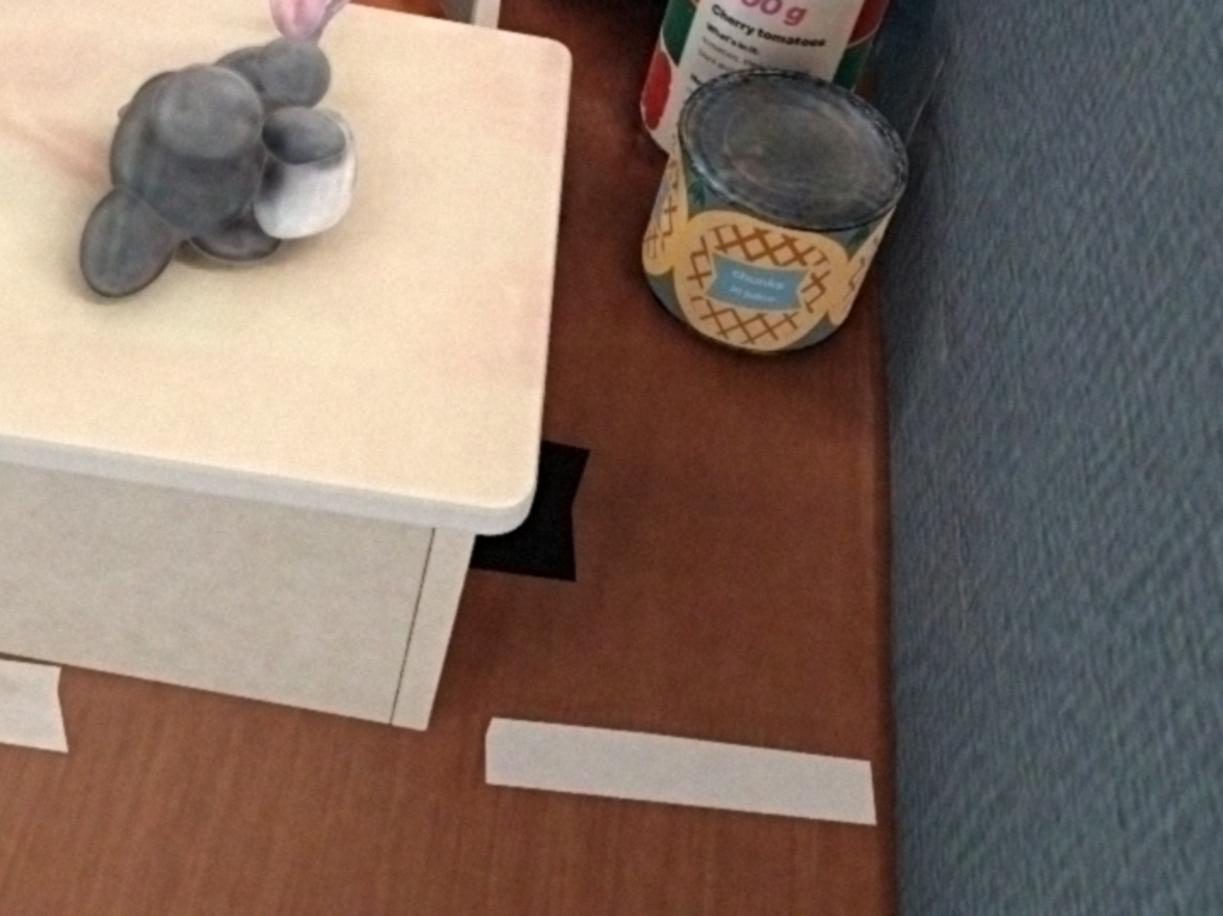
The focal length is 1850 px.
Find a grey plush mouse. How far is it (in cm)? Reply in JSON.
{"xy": [208, 179], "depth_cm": 37.8}
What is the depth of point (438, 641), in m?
0.413
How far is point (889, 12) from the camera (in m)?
0.638
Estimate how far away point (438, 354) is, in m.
0.389
